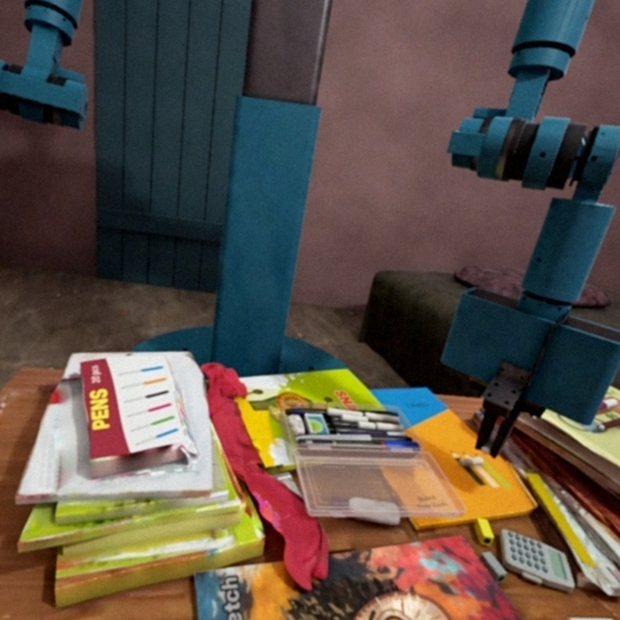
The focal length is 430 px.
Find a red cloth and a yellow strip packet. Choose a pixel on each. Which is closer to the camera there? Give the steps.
Red cloth: pixel (301, 545), depth ≈ 36.7 cm
Yellow strip packet: pixel (567, 533), depth ≈ 42.6 cm
Compare the depths: 36.7 < 42.6
Closer to the camera: red cloth
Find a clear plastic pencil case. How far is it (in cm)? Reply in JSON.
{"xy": [364, 493], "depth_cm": 42.8}
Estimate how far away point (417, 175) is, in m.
2.04
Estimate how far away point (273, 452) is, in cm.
49.0
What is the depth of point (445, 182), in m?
2.04
